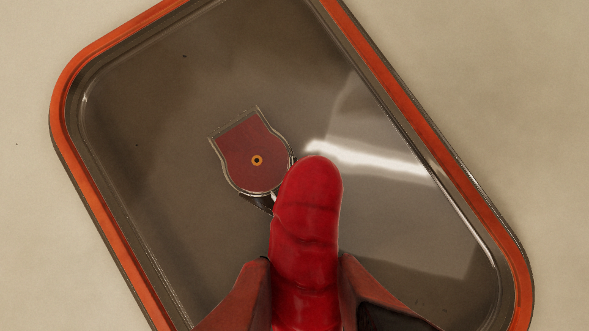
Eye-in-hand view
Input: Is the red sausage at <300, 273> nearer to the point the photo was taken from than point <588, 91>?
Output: Yep
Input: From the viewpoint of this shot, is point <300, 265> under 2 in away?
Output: Nope
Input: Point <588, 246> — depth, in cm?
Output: 14 cm
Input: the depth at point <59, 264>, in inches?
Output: 5 in
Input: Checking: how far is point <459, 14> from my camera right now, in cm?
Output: 15 cm
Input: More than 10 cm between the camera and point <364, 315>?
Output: Nope
